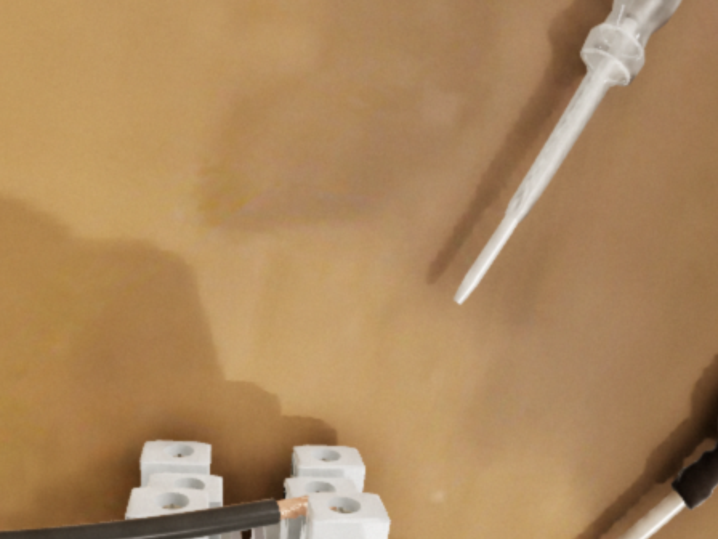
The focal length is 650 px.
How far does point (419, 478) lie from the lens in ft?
0.421

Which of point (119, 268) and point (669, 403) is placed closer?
point (119, 268)

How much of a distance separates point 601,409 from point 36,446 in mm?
119

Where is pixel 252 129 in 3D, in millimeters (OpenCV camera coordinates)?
(-18, -25, 112)

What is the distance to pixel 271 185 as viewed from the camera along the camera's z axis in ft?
0.374

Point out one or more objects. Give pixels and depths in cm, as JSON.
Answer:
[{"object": "short black wire", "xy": [117, 531], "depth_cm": 7.8}, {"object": "clear tester screwdriver", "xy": [611, 64], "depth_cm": 11.3}]

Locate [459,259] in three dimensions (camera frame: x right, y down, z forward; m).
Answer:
(0.019, -0.002, 0.123)

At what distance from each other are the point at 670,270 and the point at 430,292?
2.26 inches

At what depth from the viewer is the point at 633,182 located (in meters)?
0.129

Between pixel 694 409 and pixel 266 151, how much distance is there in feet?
0.376

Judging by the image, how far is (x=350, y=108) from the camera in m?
0.115

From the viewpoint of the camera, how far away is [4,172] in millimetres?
103

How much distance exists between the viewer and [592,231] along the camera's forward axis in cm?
12.9

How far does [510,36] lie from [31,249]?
0.098 metres

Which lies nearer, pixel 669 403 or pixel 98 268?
pixel 98 268

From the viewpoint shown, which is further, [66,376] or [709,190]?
[709,190]

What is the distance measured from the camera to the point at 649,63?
0.415 feet

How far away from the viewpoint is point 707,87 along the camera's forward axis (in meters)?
0.131
